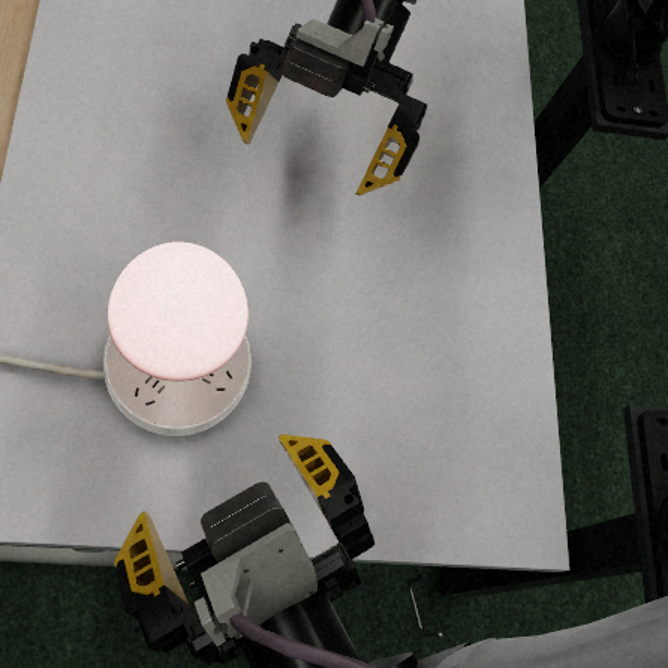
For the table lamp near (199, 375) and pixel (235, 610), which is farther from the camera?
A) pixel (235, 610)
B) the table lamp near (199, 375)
B)
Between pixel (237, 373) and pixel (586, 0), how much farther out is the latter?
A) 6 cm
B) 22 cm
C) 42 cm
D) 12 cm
B)
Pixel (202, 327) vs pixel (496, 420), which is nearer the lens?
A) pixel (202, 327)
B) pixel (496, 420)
A)
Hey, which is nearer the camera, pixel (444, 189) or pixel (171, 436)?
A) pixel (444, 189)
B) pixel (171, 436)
B)
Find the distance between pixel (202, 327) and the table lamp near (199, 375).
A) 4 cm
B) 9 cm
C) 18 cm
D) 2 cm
A)
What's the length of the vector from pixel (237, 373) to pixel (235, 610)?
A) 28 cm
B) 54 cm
A)
